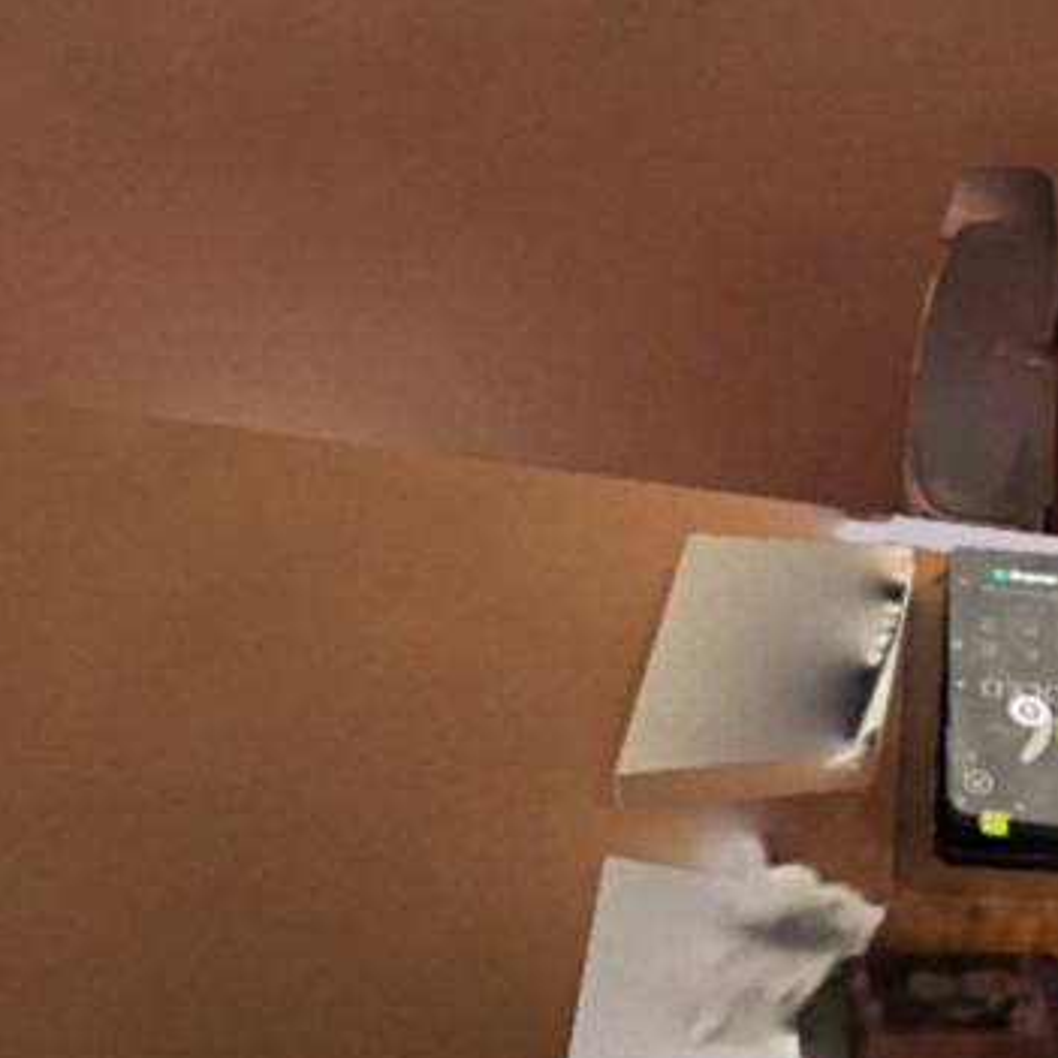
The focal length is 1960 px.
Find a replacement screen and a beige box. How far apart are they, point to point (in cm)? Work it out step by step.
Replacement screen: pixel (1023, 619), depth ~ 94.9 cm
Beige box: pixel (782, 637), depth ~ 94.5 cm
Offset in the image plane ~ 11.8 cm
Depth offset = 94.9 - 94.5 = 0.4 cm
Total distance = sqrt(offset in the image plane**2 + depth offset**2) = sqrt(11.8**2 + 0.4**2) = 11.8 cm
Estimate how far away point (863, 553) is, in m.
0.981
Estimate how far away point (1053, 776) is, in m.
0.879
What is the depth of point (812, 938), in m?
0.848
